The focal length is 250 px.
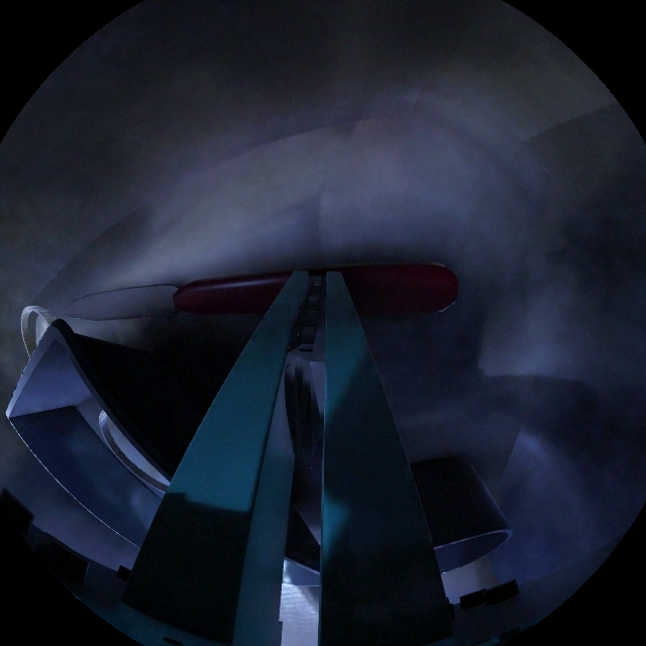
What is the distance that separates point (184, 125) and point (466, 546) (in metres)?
0.26

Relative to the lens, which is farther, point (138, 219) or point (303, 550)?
point (303, 550)

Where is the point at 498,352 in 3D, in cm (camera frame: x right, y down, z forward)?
(8.0, 1.4, 9.7)

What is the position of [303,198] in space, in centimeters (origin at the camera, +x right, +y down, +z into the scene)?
(-0.7, -4.1, 7.7)

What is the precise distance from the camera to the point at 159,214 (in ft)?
0.24

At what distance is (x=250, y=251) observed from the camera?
0.280ft

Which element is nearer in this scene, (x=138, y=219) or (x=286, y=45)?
(x=286, y=45)

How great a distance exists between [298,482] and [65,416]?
0.615 ft

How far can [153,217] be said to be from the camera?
7.5 centimetres

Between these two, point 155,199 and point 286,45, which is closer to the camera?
point 286,45

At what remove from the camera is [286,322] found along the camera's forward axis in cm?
4.3

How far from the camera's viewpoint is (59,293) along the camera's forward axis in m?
0.09

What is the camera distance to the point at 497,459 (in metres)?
0.12

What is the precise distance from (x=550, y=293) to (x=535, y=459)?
3.96 inches

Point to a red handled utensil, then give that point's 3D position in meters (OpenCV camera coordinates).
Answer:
(133, 302), at (-0.079, -0.009, 0.086)

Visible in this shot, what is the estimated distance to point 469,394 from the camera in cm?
10.6

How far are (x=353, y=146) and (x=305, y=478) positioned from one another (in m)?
0.17

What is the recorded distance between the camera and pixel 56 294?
88 millimetres
